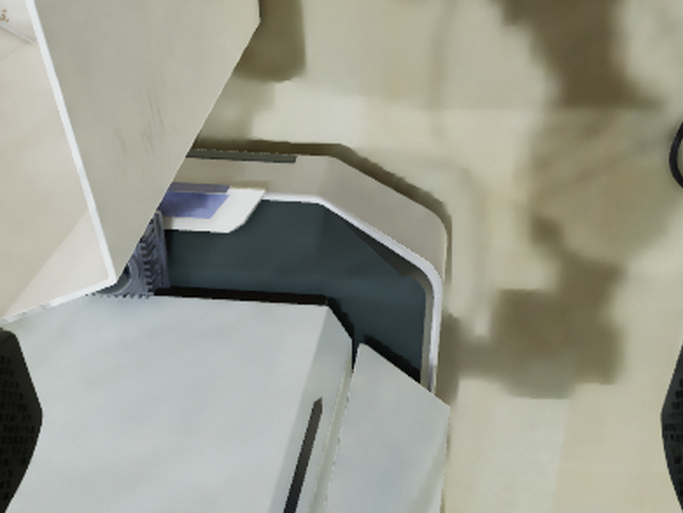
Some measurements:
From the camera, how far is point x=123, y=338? 62.4 cm
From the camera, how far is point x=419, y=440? 64.7 cm
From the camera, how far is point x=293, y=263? 67.1 cm
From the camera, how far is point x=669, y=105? 74.2 cm
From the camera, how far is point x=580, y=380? 91.5 cm
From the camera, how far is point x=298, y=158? 75.2 cm
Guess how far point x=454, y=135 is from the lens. 78.2 cm
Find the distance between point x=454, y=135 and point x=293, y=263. 23.0 cm
